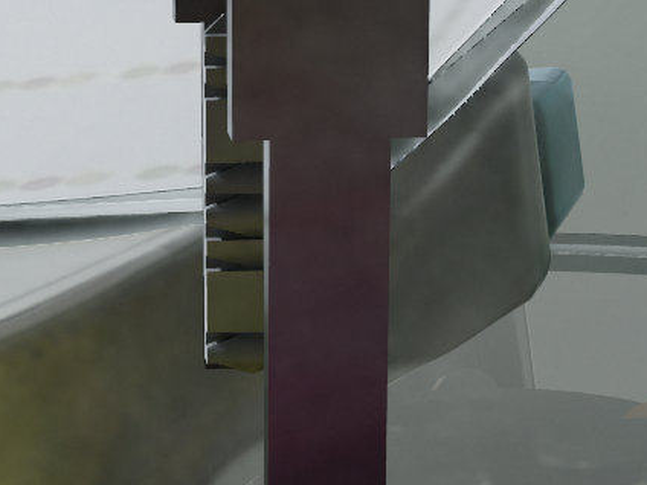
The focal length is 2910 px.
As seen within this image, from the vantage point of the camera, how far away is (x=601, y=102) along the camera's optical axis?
2195mm

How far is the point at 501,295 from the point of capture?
52.2 centimetres

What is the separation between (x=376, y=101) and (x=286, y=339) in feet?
0.083

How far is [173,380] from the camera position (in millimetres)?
420

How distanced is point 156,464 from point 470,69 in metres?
0.105

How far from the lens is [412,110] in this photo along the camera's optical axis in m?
0.280

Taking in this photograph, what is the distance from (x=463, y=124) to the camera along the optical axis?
51.0 centimetres

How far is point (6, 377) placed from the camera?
1.238 ft

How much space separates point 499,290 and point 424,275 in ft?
0.091

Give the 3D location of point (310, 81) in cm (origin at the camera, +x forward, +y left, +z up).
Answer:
(27.8, 0.1, 1.5)

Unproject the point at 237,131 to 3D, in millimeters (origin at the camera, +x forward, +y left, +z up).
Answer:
(279, 8, 11)

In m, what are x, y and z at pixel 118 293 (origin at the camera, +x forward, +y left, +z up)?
(0.405, 0.029, -0.007)

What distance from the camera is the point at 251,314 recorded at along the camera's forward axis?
36.9 centimetres

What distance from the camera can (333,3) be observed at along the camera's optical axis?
0.908 ft

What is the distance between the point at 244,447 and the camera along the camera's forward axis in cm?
44.2
